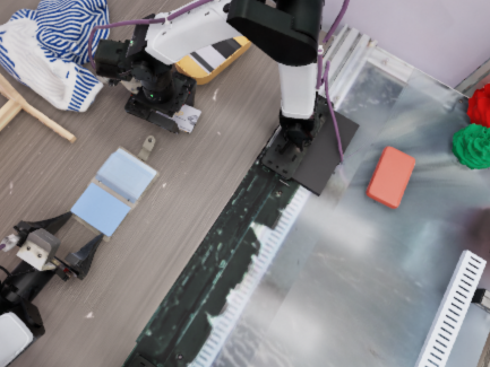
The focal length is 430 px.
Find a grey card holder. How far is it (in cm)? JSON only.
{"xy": [119, 194], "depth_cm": 85.3}
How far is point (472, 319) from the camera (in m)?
0.83
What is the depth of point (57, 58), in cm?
86.3
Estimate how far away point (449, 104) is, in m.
0.98
